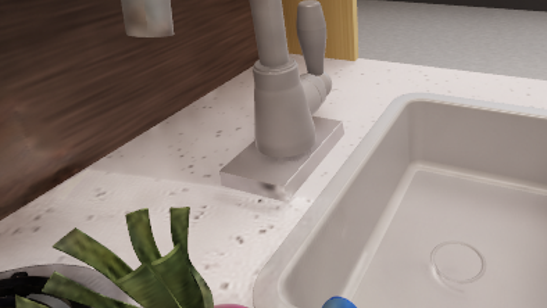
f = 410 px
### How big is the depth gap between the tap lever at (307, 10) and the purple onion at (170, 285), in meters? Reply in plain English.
The front-to-back separation from the purple onion at (170, 285) back to the tap lever at (307, 10) is 0.160 m.

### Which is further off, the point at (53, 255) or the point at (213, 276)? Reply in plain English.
Of the point at (53, 255) and the point at (213, 276), the one sitting further away is the point at (53, 255).

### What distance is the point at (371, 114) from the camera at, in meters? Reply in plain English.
Along the camera's viewing axis, the point at (371, 114) is 0.349 m out.

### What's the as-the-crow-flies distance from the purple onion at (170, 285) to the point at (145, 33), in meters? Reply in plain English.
The distance from the purple onion at (170, 285) to the point at (145, 33) is 0.108 m.

